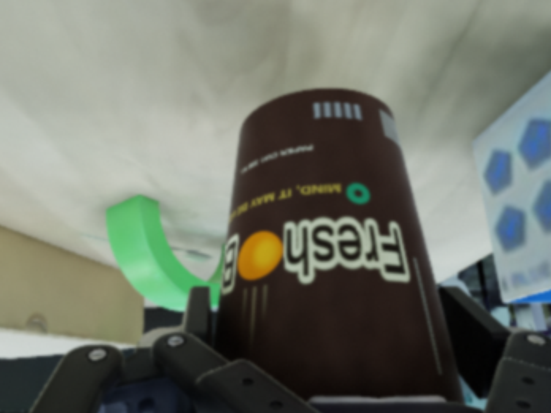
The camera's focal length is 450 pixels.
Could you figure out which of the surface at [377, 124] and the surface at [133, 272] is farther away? surface at [133, 272]
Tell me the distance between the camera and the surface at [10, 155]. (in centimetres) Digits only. 25.9
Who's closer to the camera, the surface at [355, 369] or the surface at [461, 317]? surface at [355, 369]
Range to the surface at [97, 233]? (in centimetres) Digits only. 38.5
